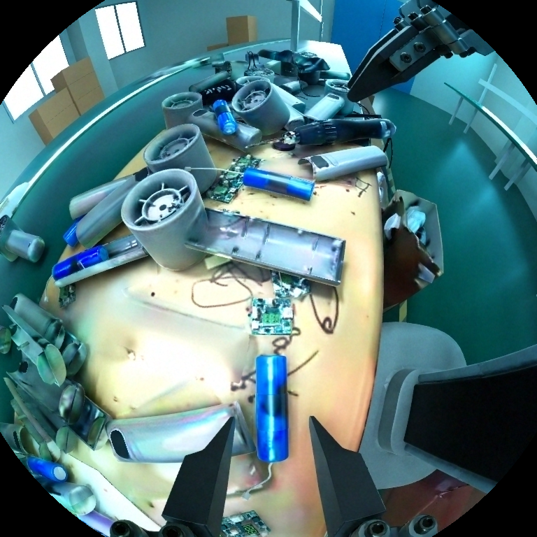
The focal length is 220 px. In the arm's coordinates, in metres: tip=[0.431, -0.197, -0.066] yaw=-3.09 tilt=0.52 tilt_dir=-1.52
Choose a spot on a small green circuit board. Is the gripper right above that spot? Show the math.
Small green circuit board: at (279, 312)
Going straight down, the gripper lands at: (271, 414)
Error right in the picture ≈ 0.005 m
Error up in the picture ≈ 0.063 m
Picture right, in the arm's axes = (cos(yaw), sin(yaw)) = (cos(-3.09), sin(-3.09)) = (-0.999, -0.052)
Picture up, in the arm's axes = (-sin(yaw), cos(yaw)) = (0.052, -0.999)
Move = error right * picture right + error up * picture up = 0.005 * (-0.999, -0.052) + 0.063 * (0.052, -0.999) = (-0.002, -0.063) m
New position = tip + move = (0.431, -0.197) + (-0.002, -0.063) = (0.429, -0.260) m
Distance to move = sqrt((-0.002)^2 + (-0.063)^2) = 0.063 m
Lined up (within 0.02 m)? 0.063 >= 0.02, so no
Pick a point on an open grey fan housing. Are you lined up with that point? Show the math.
Open grey fan housing: at (147, 210)
Going straight down, the gripper lands at: (271, 414)
Error right in the picture ≈ -0.087 m
Error up in the picture ≈ 0.122 m
Picture right, in the arm's axes = (cos(yaw), sin(yaw)) = (cos(-3.09), sin(-3.09)) = (-0.999, -0.052)
Picture up, in the arm's axes = (-sin(yaw), cos(yaw)) = (0.052, -0.999)
Move = error right * picture right + error up * picture up = -0.087 * (-0.999, -0.052) + 0.122 * (0.052, -0.999) = (0.093, -0.117) m
New position = tip + move = (0.431, -0.197) + (0.093, -0.117) = (0.524, -0.314) m
Distance to move = sqrt(0.093^2 + (-0.117)^2) = 0.149 m
Lined up (within 0.02 m)? 0.149 >= 0.02, so no
